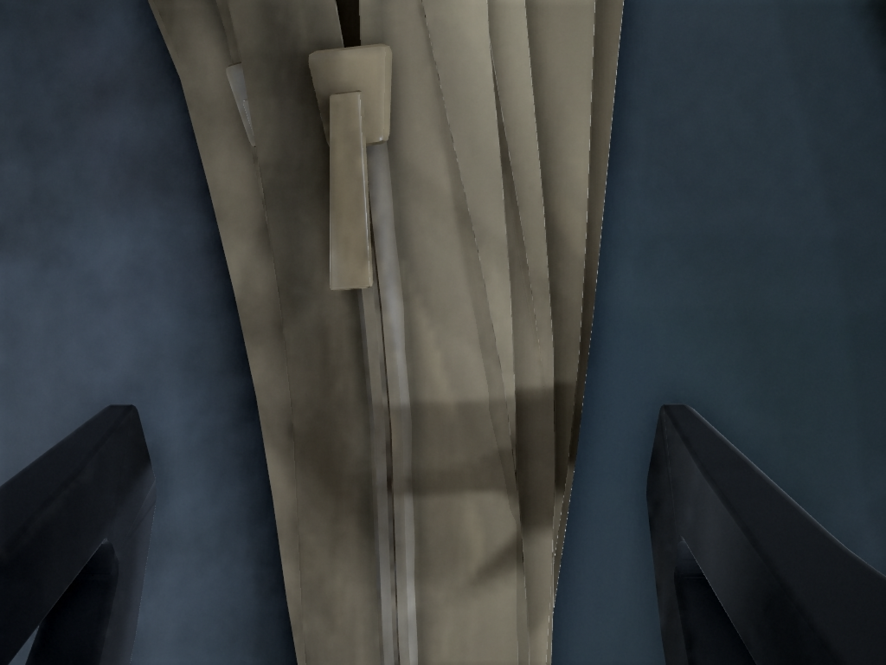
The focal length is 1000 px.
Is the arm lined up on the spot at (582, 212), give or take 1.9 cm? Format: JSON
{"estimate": false}

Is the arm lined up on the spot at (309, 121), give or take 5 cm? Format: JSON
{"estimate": true}

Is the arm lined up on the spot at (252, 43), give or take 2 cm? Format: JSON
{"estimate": false}

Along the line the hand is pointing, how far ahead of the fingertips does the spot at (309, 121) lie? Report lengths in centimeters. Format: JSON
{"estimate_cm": 1.0}

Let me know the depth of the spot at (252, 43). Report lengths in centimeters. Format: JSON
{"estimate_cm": 10.0}

